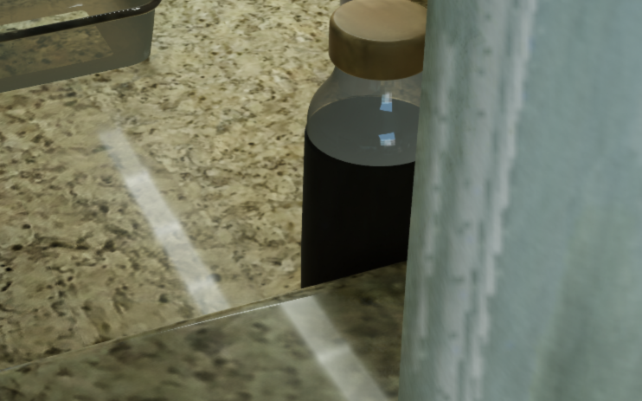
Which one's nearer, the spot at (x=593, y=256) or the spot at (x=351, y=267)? spot at (x=593, y=256)
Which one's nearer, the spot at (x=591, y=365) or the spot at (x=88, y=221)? spot at (x=591, y=365)
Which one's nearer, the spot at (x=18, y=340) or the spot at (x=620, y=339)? spot at (x=620, y=339)
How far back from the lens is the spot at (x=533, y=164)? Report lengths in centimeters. 30.2
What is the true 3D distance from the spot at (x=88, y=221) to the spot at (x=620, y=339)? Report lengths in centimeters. 58.9
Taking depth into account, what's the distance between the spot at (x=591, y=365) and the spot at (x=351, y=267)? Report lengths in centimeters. 34.6
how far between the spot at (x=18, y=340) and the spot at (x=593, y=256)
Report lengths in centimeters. 52.2
